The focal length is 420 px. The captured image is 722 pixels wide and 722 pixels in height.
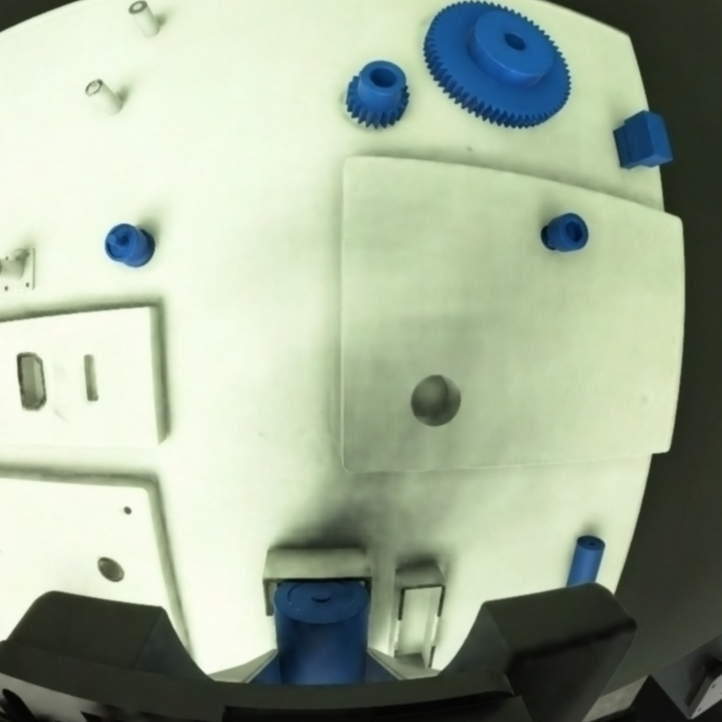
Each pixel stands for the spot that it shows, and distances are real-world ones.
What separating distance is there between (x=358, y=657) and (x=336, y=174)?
6.56 inches

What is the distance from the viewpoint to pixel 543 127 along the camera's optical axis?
0.146m

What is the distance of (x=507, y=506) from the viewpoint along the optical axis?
0.524 feet

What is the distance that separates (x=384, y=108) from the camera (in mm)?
128

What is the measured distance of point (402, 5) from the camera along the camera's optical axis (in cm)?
13.4

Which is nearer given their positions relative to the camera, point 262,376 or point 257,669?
point 257,669

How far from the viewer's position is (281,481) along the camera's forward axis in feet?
0.485

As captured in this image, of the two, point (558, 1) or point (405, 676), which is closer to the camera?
point (405, 676)

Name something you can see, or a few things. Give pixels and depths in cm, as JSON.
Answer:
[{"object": "thin blue cylinder", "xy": [583, 555], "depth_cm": 15.6}, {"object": "small blue fastener", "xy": [573, 231], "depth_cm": 12.7}, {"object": "small blue gear", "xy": [379, 97], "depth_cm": 12.0}, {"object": "large blue round gear", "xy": [503, 54], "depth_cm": 12.1}, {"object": "blue block", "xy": [632, 136], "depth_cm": 13.6}]

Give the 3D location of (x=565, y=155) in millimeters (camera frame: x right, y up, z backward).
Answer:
(86, 88, -148)

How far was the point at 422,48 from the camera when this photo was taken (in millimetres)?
137

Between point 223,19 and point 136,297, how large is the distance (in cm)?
12.2

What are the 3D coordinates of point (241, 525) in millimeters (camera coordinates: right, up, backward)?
(-46, -63, -148)

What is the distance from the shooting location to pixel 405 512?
155mm

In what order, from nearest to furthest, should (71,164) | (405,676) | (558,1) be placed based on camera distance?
1. (405,676)
2. (71,164)
3. (558,1)

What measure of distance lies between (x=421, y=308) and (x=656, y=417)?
4.60 inches

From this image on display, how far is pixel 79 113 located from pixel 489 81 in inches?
6.39

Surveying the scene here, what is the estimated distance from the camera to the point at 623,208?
0.139m
